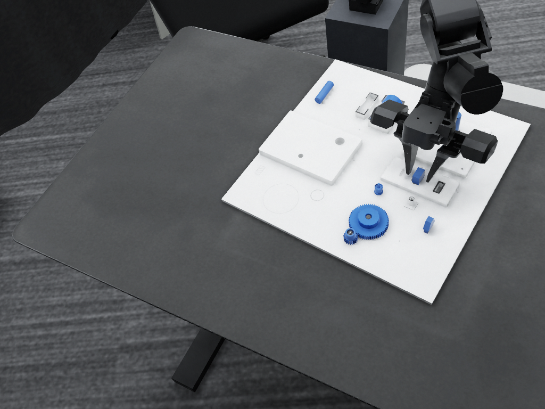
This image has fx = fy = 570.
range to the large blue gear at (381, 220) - 896 mm.
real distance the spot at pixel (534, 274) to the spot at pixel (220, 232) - 483 mm.
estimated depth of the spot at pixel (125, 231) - 973 mm.
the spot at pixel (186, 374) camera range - 1560 mm.
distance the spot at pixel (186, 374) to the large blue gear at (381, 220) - 894 mm.
